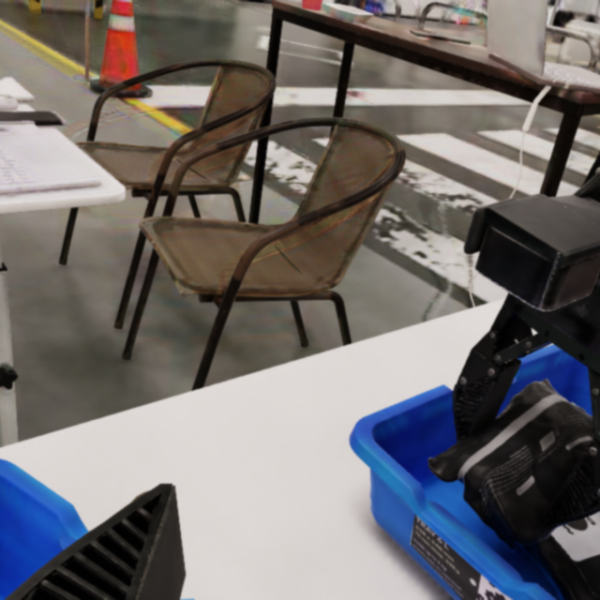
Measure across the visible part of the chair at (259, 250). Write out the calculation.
Real size ≈ 53.0 cm
Edge pixels: (148, 217), (344, 275)
Apparent size = sqrt((344 - 148)^2 + (275 - 217)^2) = 204 px
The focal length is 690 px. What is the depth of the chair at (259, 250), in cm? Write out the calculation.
Depth = focal length * real size / apparent size = 690 * 53.0 / 204 = 179.3 cm
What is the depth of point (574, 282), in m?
0.29
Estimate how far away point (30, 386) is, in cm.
179.1
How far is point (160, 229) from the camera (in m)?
1.73
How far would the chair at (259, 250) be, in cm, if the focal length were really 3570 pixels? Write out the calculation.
Depth = focal length * real size / apparent size = 3570 * 53.0 / 204 = 927.5 cm
